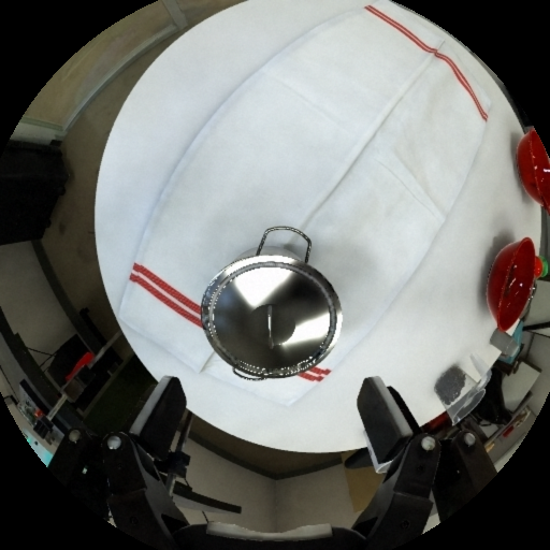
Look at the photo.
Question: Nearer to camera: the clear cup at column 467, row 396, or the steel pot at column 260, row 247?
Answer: Going with the steel pot.

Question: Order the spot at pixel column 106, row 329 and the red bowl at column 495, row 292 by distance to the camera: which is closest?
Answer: The red bowl at column 495, row 292 sits closer.

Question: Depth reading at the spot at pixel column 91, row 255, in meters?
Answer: I'd say 0.916 m.

